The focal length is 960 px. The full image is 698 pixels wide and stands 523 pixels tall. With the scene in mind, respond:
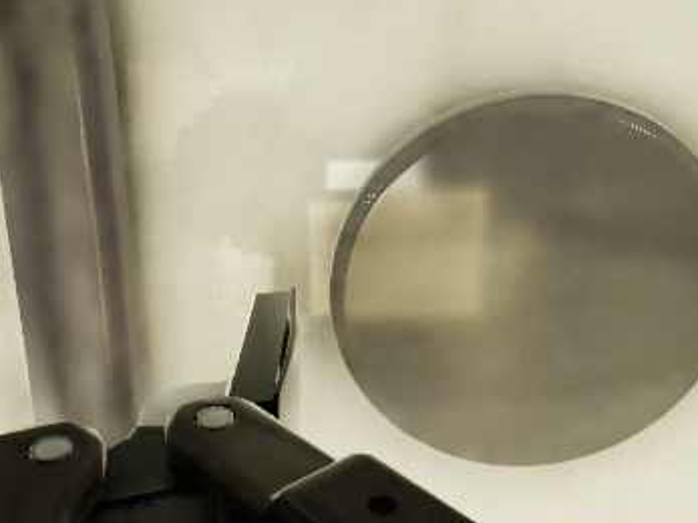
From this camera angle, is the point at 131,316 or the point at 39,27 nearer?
the point at 39,27

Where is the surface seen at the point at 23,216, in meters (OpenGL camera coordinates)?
(-0.055, 0.008, -0.161)

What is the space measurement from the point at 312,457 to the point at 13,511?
3.1 cm

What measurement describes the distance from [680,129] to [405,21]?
5.1cm

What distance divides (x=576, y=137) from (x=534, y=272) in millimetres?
24

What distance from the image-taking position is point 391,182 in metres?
0.158

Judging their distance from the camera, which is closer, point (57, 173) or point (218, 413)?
point (218, 413)

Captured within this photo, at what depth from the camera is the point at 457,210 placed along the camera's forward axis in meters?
0.160

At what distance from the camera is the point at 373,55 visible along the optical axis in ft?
0.517

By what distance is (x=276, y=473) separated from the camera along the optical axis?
0.336 ft

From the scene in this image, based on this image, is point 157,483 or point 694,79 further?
point 694,79

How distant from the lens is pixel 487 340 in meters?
0.169

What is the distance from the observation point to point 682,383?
0.568 ft

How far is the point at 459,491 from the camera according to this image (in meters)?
0.192

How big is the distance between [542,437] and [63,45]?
0.108 metres

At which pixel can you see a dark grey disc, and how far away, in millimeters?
(453, 296), 166 millimeters

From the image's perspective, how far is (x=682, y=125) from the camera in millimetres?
162

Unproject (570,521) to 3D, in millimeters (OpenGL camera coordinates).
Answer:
(45, -53, -195)
